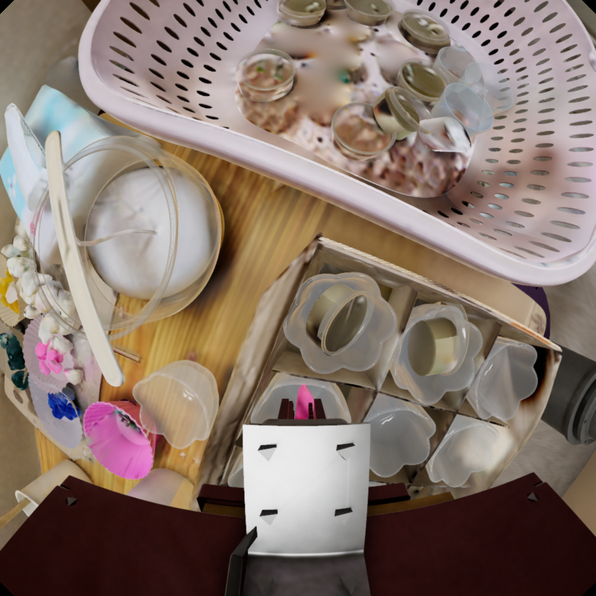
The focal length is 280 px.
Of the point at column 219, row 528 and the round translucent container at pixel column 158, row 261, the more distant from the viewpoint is the round translucent container at pixel column 158, row 261.
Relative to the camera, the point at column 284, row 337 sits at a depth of 15.7 cm.
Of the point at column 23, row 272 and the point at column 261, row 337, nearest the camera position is the point at column 261, row 337.
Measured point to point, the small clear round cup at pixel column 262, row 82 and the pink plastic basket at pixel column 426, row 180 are 14.0 cm apart.
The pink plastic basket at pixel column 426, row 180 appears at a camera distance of 18.2 cm.
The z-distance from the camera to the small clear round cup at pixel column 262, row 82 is 16.3 cm.
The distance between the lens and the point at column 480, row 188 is 17.3 cm.
